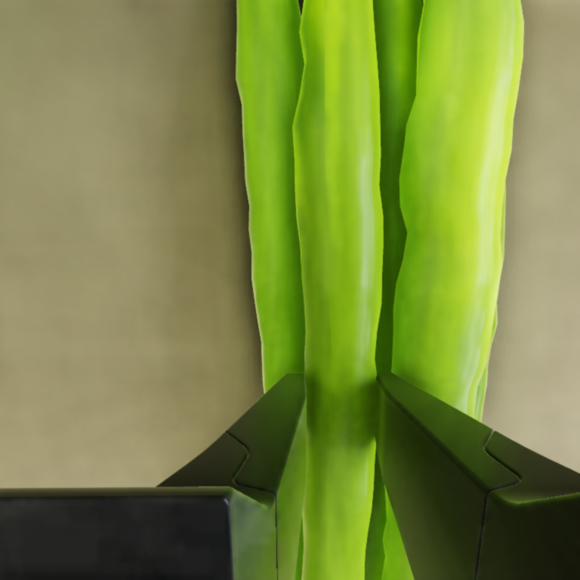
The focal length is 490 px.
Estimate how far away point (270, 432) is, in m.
0.074
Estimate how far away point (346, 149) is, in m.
0.091
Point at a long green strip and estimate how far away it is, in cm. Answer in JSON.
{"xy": [450, 137], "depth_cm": 9.2}
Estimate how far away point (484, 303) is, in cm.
9.9
